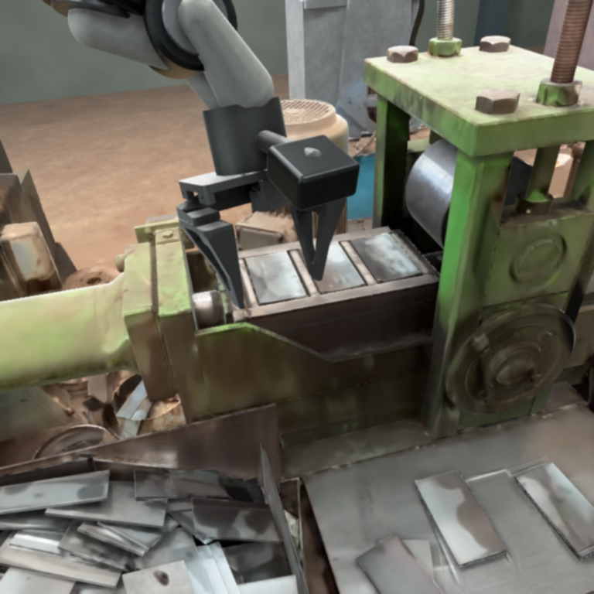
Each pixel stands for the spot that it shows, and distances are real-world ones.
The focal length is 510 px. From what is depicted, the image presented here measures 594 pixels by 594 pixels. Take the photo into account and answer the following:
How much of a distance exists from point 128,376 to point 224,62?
67.21 inches

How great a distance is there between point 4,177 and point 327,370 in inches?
64.91

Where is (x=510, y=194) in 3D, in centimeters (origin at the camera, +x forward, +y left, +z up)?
(63.1, -26.5, 12.7)

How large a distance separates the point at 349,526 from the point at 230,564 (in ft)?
0.533

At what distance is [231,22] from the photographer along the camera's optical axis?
0.323 m

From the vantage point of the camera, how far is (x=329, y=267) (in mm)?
695

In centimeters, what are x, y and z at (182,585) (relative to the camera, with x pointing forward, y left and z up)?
(48.9, 11.0, -27.7)

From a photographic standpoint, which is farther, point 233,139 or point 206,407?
point 206,407

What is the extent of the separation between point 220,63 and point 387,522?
0.555 m

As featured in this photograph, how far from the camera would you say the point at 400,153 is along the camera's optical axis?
73.1cm

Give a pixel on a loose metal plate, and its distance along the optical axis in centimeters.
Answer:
(458,522), 62.4 centimeters

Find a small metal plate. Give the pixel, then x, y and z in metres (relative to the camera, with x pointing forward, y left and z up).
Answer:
(398, 563), at (0.587, -0.117, -0.307)

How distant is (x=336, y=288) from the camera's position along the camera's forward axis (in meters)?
0.654

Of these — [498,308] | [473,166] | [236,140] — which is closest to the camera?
[236,140]

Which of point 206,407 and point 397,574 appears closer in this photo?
point 397,574

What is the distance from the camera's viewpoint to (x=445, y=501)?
0.647 meters

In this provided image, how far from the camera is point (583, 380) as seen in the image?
826mm

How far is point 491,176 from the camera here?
50.3cm

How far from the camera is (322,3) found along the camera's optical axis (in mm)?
1527
